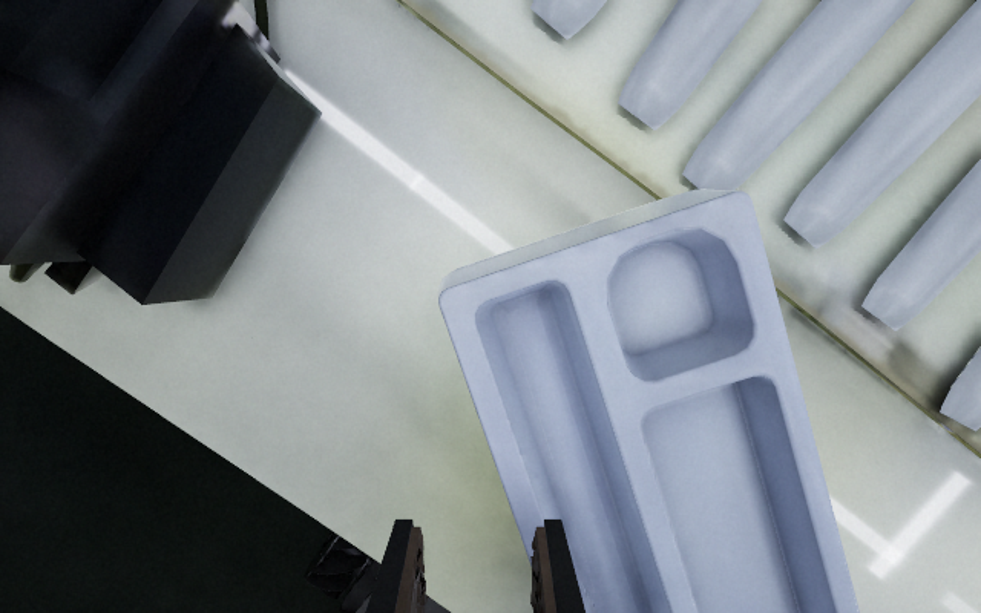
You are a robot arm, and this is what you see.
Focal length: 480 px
How far is the point at x=590, y=422 beyond where the jaws currently end, along the gripper axis? A rough figure will do. Spell it out.
Answer: Five centimetres.
Alignment to the point at x=83, y=203, two components please: lateral and vertical. A rough figure will do. Spell it out.
Answer: Nineteen centimetres left / seven centimetres up.
Relative to the gripper, is the point at x=590, y=422 on the left?
Answer: No.
